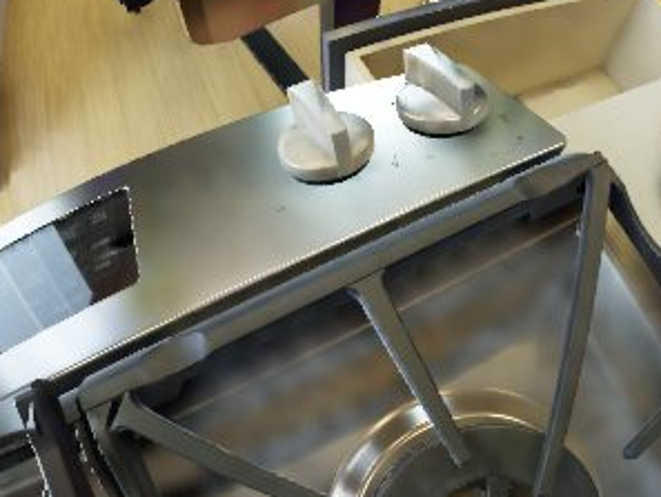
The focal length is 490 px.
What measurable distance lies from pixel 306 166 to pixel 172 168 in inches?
3.77

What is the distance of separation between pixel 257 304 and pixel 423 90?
15.1cm

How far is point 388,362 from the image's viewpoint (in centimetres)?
24.2

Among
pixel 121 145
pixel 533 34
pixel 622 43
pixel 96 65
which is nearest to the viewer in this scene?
pixel 533 34

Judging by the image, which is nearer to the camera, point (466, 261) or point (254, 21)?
point (466, 261)

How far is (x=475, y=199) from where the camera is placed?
21.5 centimetres

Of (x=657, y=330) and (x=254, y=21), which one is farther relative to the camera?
(x=254, y=21)

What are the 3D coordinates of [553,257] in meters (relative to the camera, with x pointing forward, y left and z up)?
(0.248, -0.121, -0.005)

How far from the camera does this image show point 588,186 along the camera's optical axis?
0.216 meters

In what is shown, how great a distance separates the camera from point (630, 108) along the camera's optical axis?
28.9 centimetres

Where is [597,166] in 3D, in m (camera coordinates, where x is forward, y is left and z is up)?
(0.216, -0.132, 0.042)

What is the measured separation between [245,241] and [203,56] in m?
1.487

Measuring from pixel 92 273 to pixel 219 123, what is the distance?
1236mm

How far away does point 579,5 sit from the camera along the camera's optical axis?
0.685 metres

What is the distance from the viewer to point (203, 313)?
0.695ft

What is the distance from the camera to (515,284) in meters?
0.247

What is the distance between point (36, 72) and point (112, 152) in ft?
2.012

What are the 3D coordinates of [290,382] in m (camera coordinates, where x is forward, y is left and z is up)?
(0.224, 0.020, -0.062)

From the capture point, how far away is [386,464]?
22.6cm

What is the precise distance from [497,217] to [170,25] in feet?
5.666

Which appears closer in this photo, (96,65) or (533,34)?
(533,34)

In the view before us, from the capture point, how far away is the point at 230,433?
0.228 m

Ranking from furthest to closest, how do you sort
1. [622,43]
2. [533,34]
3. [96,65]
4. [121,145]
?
[96,65], [121,145], [622,43], [533,34]
